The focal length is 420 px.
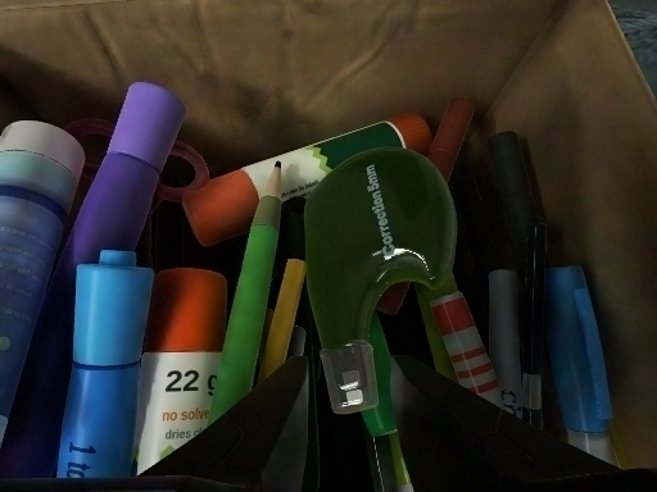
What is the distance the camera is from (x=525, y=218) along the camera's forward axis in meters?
0.151

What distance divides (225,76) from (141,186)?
5.5cm

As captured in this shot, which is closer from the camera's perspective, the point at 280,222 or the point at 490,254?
the point at 280,222

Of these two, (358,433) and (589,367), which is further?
(358,433)

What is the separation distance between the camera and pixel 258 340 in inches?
4.66

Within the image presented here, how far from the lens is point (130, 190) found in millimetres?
121

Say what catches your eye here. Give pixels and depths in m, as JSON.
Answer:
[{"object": "green pencil", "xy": [261, 249], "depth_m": 0.128}, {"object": "dark green tape dispenser", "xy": [388, 218], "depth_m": 0.128}, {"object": "blue marker", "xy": [94, 401], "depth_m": 0.100}]

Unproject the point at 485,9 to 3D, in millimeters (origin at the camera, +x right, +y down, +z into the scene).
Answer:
(53, -80, 144)

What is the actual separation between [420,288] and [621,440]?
77mm

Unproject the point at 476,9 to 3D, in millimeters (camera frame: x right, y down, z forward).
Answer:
(50, -80, 143)

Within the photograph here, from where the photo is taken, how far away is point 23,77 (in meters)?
0.141

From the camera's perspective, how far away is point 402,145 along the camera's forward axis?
16.9cm

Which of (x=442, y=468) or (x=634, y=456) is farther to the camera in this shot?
(x=634, y=456)

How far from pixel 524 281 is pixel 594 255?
0.023m

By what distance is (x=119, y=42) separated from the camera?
0.136 m

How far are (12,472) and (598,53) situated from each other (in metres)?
0.200

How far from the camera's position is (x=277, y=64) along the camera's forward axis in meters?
0.151

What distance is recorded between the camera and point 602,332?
13.9cm
